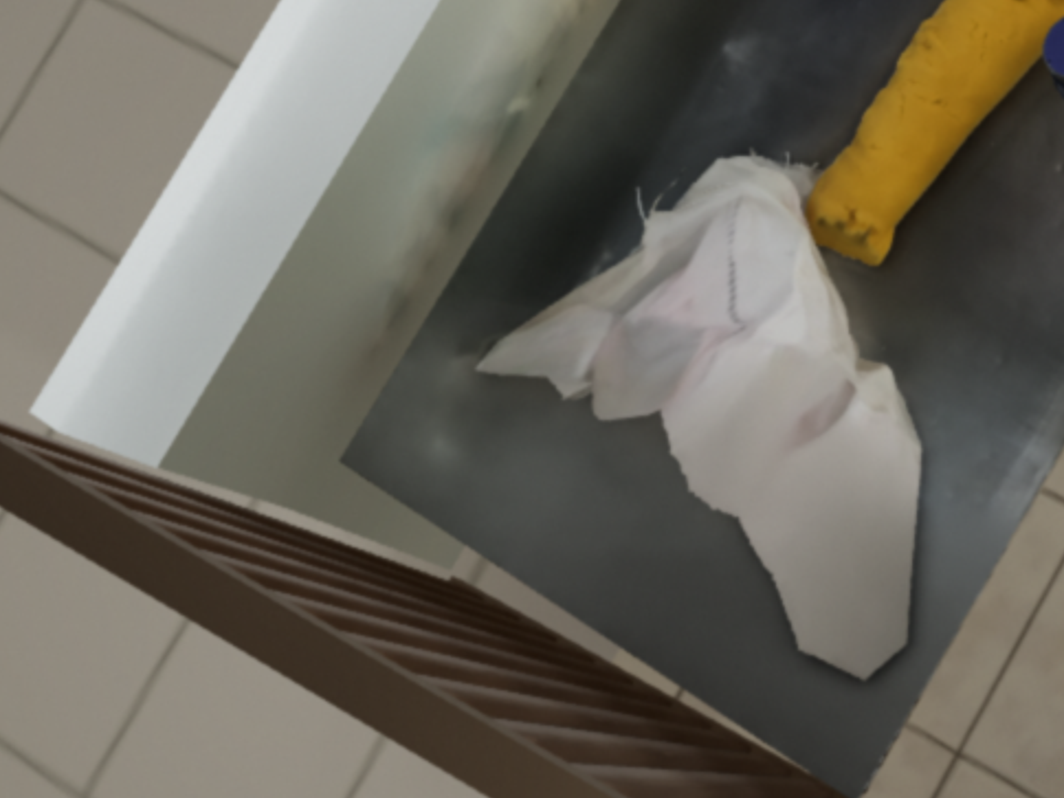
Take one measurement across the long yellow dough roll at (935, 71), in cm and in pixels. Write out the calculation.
Actual size ≈ 13.1 cm
Edge pixels: (905, 48), (989, 112)
Apparent size = sqrt((989 - 905)^2 + (112 - 48)^2) = 106 px
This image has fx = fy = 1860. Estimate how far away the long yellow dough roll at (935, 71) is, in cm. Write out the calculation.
Distance from the camera = focal length * actual size / apparent size = 1860 * 13.1 / 106 = 229.9 cm
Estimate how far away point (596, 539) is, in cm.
233.6
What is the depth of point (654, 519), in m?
2.324
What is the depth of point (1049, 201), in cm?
228.9
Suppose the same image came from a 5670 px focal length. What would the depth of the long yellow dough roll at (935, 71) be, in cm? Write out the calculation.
Distance from the camera = focal length * actual size / apparent size = 5670 * 13.1 / 106 = 700.7 cm
